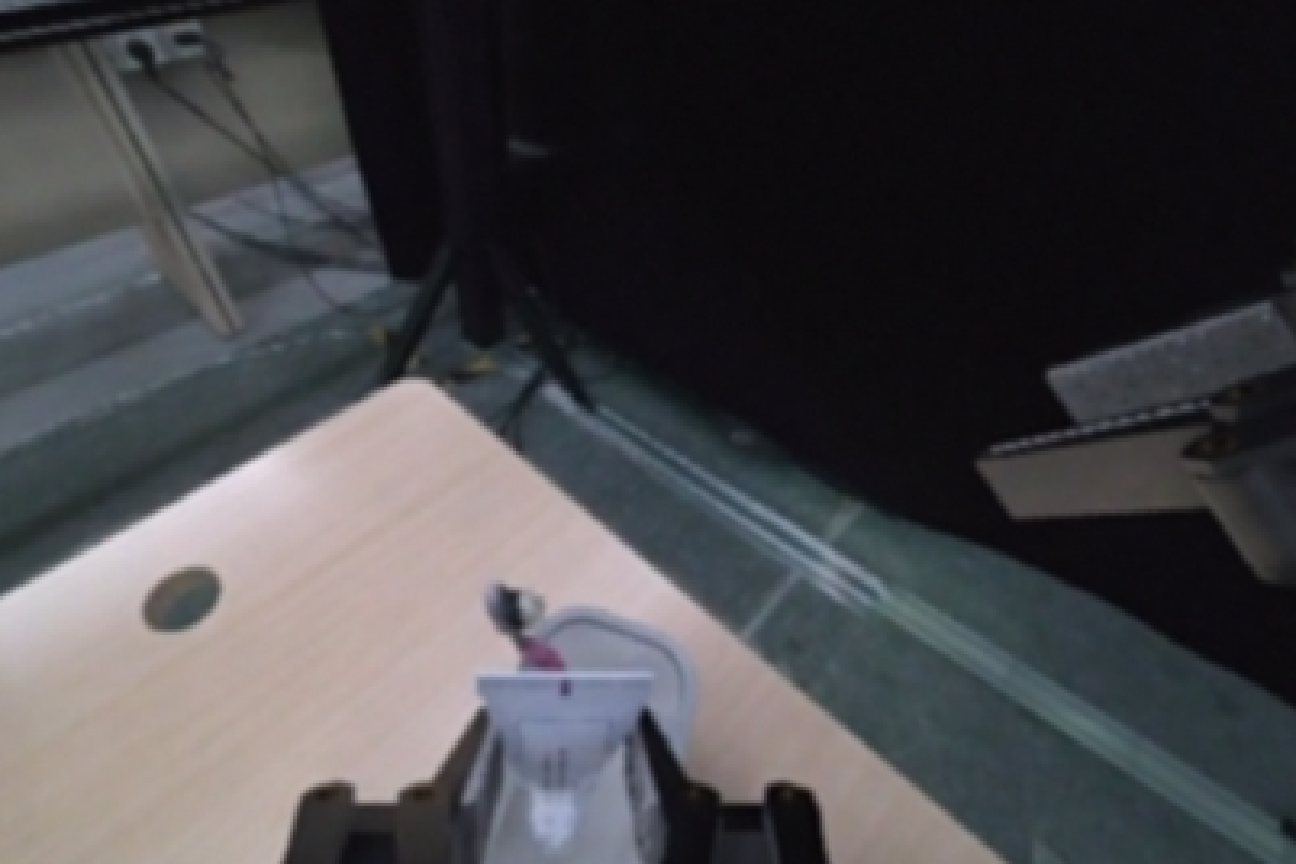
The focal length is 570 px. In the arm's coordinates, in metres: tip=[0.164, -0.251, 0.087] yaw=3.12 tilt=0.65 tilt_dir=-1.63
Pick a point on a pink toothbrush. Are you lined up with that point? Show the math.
Pink toothbrush: at (507, 610)
Spot straight below the gripper: (559, 812)
Offset right in the picture ≈ -0.022 m
Offset up in the picture ≈ 0.045 m
Picture right, in the arm's axes = (cos(yaw), sin(yaw)) = (cos(3.12), sin(3.12)) = (-1.000, 0.022)
Picture up, in the arm's axes = (-sin(yaw), cos(yaw)) = (-0.022, -1.000)
Move = offset right × picture right + offset up × picture up = -0.022 × (-1.000, 0.022) + 0.045 × (-0.022, -1.000) = (0.021, -0.045) m
Goal = tip + move = (0.164, -0.251) + (0.021, -0.045) = (0.185, -0.296) m
Length of the move = √(0.021² + (-0.045)²) = 0.050 m
Lined up (within 0.02 m)? 0.050 ≥ 0.02, so no
